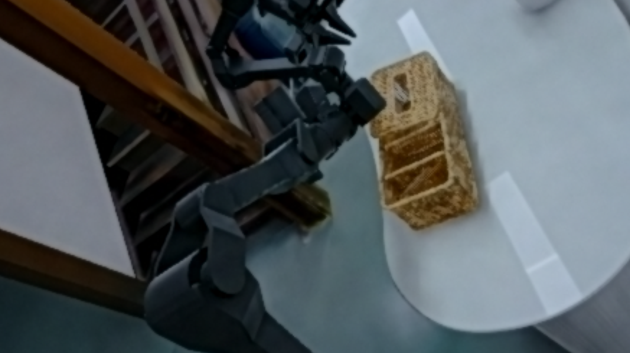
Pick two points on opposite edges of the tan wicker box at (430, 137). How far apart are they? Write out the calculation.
Real span ≈ 15.2 cm
Edge pixels: (379, 149), (462, 131)
Span in the image = √((462 - 379)² + (149 - 131)²) = 85 px
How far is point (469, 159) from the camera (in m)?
0.698
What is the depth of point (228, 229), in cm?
35.5
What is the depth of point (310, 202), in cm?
191.7
